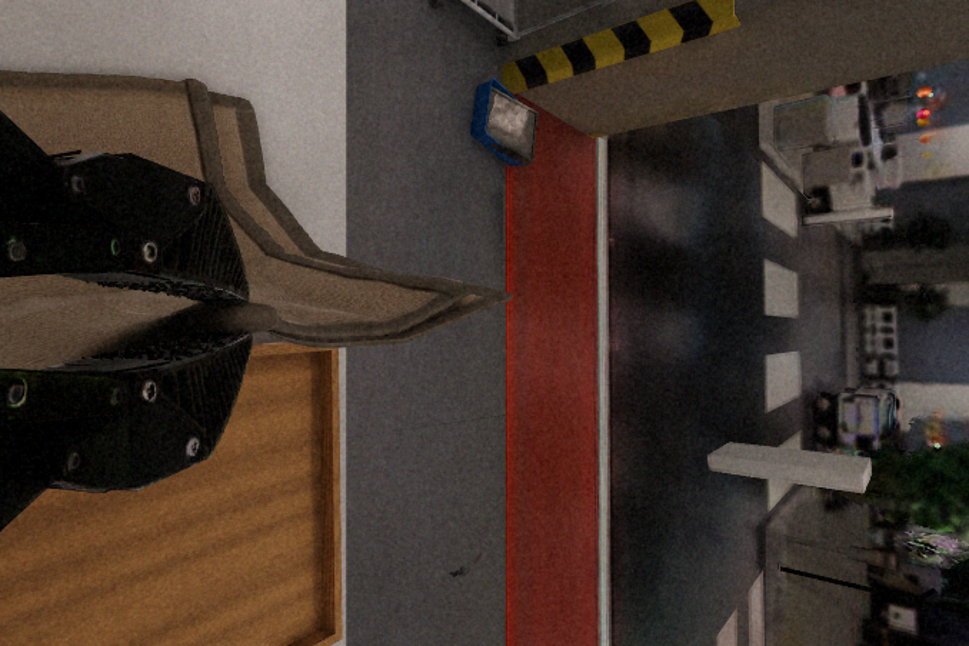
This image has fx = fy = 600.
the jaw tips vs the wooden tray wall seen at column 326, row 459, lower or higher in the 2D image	higher
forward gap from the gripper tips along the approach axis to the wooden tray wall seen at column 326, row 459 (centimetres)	32.3
